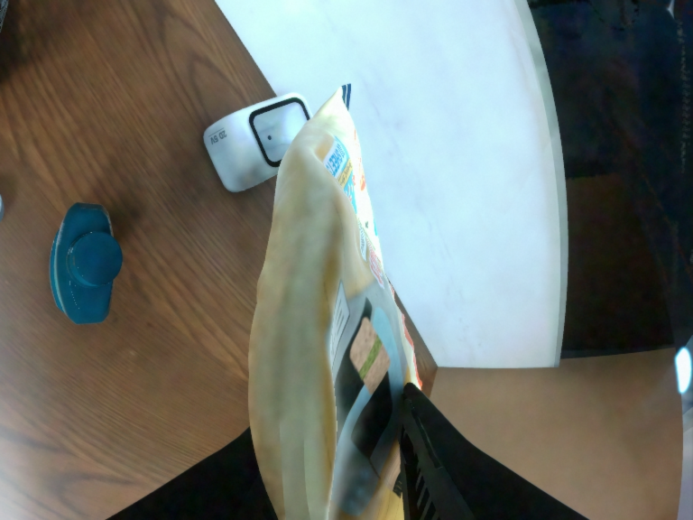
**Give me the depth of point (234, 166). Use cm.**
34.6 cm

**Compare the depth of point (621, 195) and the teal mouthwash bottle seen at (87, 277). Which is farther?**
point (621, 195)

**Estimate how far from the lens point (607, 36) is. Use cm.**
24.0 cm

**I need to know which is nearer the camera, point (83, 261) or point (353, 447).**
point (353, 447)

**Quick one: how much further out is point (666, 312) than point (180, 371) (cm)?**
18.7 cm

